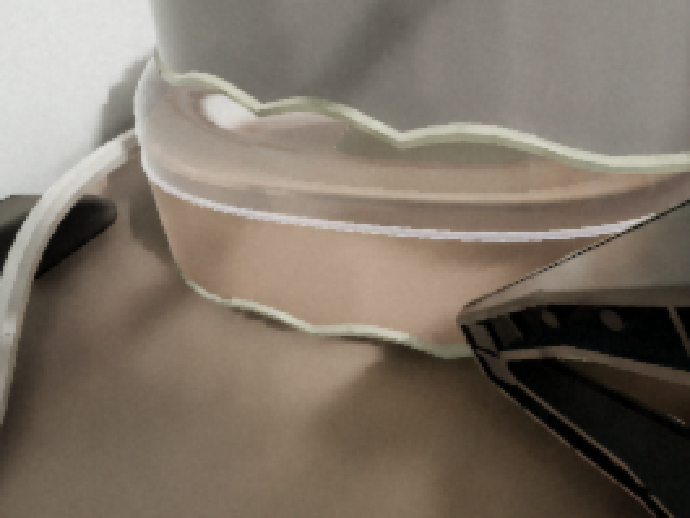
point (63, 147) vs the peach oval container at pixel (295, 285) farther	Point (63, 147)
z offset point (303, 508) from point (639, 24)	0.045 m
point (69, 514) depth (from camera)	0.122 m
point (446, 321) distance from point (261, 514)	0.049 m
